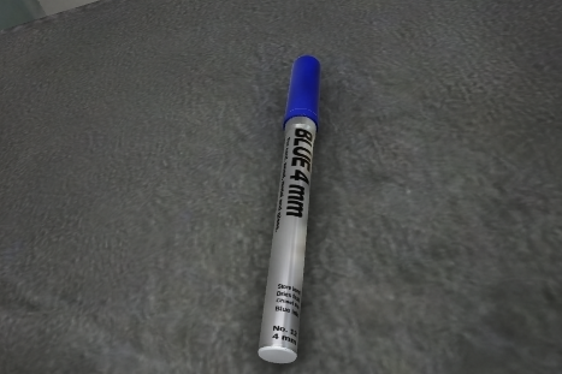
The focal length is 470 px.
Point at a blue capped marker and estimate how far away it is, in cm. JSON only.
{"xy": [289, 203], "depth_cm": 19.4}
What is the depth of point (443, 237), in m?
0.186
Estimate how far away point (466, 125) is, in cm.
21.9
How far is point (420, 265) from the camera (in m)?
0.181
